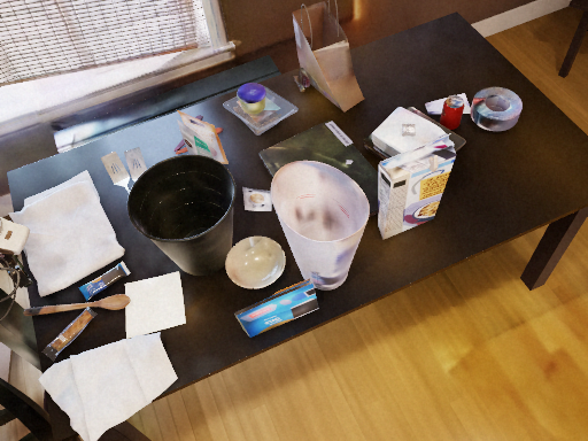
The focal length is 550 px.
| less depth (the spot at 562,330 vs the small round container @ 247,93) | the small round container @ 247,93 |
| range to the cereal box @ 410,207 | 150 centimetres |
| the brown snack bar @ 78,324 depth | 149 centimetres |
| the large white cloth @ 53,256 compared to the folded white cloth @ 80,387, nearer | the folded white cloth |
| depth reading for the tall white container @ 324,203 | 146 centimetres |
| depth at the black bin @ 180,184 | 153 centimetres |
